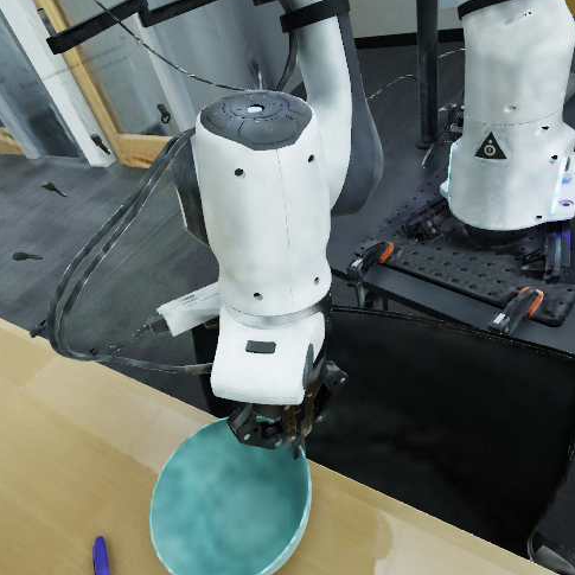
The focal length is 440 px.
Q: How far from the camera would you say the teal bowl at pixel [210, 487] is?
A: 50.9 centimeters
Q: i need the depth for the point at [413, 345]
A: 49.6 centimeters
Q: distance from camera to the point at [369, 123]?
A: 35.2 centimeters
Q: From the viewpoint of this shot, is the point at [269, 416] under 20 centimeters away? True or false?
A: False
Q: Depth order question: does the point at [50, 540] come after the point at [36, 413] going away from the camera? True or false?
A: False
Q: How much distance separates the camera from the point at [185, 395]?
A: 164.7 centimeters
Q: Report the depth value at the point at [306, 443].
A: 67.9 centimeters
